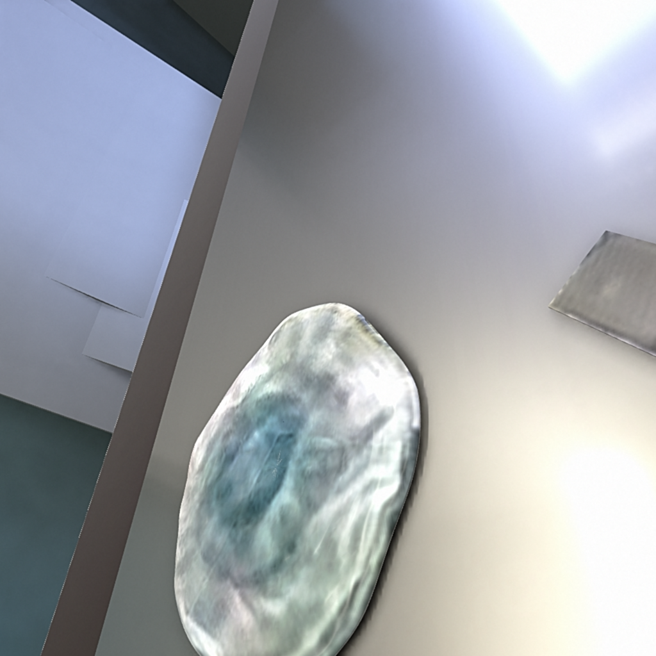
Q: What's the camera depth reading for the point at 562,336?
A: 20 cm
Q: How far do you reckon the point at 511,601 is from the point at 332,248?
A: 23 cm
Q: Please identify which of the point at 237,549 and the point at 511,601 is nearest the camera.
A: the point at 511,601
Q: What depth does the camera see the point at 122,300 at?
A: 137 cm
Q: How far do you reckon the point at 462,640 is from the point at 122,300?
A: 132 cm
